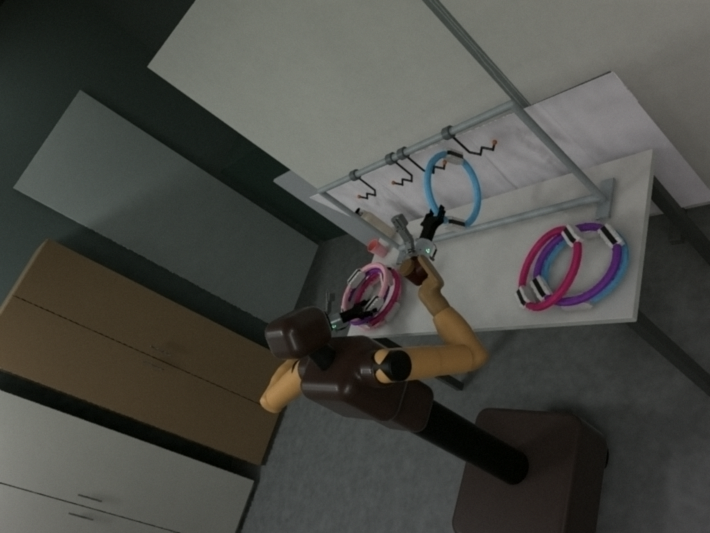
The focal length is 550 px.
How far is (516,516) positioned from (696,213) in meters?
1.45

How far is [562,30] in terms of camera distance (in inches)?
69.83

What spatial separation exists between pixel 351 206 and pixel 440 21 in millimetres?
1056

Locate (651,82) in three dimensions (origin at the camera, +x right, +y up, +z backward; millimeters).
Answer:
(989, 614, -1839)

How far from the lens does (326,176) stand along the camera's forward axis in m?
3.00

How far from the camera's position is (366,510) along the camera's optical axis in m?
2.90

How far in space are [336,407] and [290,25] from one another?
1.44 meters

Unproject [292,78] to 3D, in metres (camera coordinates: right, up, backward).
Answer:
(-0.271, 0.814, -2.382)

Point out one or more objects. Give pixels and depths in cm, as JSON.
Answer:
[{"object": "blue ring", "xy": [450, 155], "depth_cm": 193.1}, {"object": "rack", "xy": [602, 203], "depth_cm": 173.7}, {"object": "purple ring", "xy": [615, 243], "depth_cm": 156.9}, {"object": "light pink ring", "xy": [351, 284], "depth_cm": 245.4}, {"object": "dark pink ring", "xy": [527, 302], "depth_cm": 172.0}]

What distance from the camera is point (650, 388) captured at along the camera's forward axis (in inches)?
82.39

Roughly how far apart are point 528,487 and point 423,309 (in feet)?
2.45

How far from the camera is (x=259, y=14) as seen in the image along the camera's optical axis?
211.7 centimetres

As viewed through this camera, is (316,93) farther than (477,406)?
No

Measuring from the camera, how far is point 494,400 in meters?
2.62

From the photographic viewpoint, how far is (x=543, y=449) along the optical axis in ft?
6.62

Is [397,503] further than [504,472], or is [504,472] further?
[397,503]

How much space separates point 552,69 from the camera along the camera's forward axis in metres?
1.92
